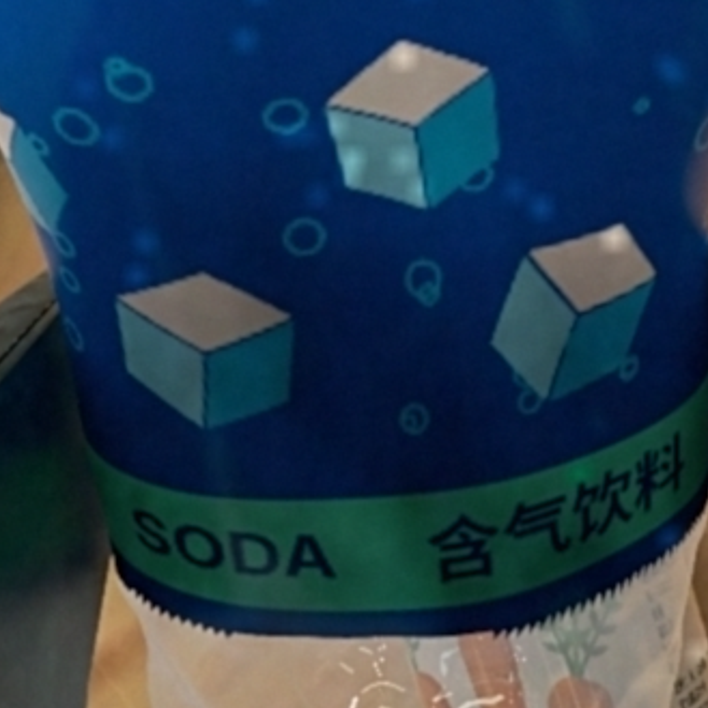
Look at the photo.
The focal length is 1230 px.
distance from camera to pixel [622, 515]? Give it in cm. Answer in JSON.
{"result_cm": 12.5}
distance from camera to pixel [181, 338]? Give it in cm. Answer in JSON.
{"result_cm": 10.6}
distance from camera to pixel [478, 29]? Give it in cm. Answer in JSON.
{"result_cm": 8.9}
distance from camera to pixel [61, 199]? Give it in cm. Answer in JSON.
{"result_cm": 9.8}
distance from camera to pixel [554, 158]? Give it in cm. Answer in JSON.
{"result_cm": 9.8}
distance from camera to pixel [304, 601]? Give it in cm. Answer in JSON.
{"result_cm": 12.2}
